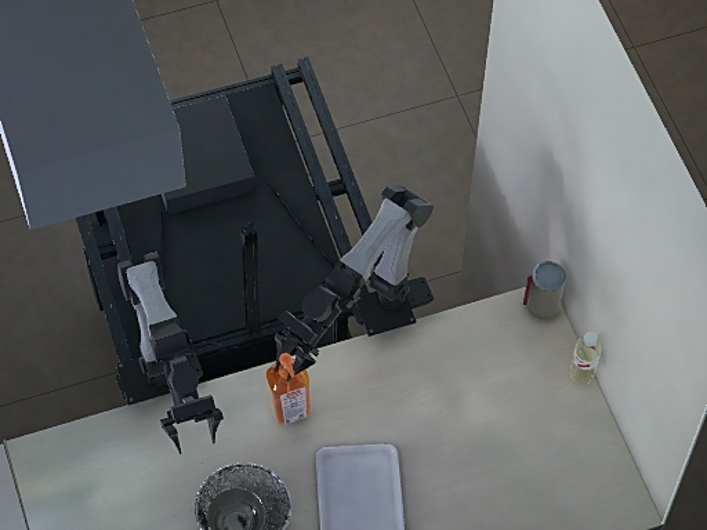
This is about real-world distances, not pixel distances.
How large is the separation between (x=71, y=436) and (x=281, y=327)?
57.4 cm

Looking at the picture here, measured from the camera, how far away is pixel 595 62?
13.250 feet

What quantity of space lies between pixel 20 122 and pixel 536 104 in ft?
7.116

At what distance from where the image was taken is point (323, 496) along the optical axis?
4484 mm

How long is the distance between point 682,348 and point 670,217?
1.018ft

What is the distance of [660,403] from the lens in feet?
13.956

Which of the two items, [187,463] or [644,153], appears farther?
[187,463]

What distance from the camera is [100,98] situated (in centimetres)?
256.1

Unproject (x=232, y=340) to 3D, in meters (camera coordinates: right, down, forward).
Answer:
(-0.295, 0.183, 4.710)

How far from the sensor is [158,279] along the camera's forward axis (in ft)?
14.009

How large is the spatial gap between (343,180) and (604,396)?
0.866 metres

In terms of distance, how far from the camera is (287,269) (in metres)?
4.795

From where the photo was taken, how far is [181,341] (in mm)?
4108

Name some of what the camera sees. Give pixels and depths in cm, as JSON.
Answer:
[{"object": "grey cylindrical container", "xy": [546, 282], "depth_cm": 462.5}, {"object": "large silver container", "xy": [287, 509], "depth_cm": 440.1}, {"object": "orange soap bottle", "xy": [294, 407], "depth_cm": 450.7}]

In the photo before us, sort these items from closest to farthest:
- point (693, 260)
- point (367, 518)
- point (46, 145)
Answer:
point (46, 145) < point (693, 260) < point (367, 518)

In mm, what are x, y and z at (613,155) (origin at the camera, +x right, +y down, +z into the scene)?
(551, -233, 4093)

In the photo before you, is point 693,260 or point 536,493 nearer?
point 693,260

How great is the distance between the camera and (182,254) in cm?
480.8
